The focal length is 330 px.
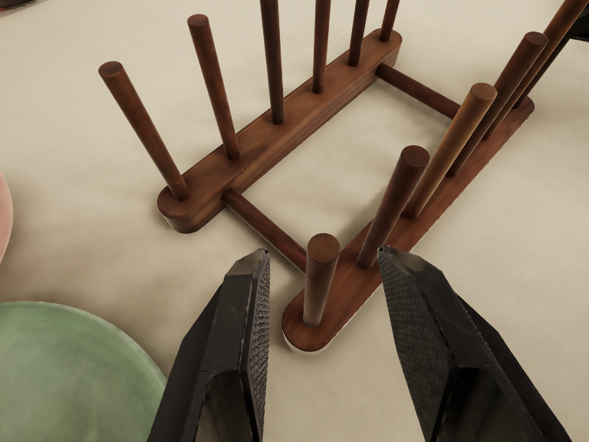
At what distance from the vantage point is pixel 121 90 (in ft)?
0.374

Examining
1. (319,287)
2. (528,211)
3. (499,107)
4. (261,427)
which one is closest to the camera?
(261,427)

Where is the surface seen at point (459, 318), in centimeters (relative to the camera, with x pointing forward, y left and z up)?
(6.2, -3.1, -1.8)

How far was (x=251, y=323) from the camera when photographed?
0.206 feet

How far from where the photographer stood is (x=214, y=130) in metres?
0.226

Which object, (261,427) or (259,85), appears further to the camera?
(259,85)

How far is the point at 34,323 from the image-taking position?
0.482 ft

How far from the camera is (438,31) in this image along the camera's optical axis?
0.278 metres

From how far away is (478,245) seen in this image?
18.2 cm

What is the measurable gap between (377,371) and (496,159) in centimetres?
15.5

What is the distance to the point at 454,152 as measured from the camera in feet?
0.403

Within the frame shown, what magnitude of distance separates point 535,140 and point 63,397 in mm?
303

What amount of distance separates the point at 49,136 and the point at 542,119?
34.2 centimetres

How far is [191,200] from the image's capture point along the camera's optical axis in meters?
0.177

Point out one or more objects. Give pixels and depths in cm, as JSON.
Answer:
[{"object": "wooden dish rack", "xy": [244, 150], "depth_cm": 19.3}]

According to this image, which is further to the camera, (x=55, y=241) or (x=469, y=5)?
(x=469, y=5)

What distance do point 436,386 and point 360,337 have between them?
103 millimetres

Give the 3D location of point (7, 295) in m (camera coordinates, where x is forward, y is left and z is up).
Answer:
(0.172, 0.151, -0.039)
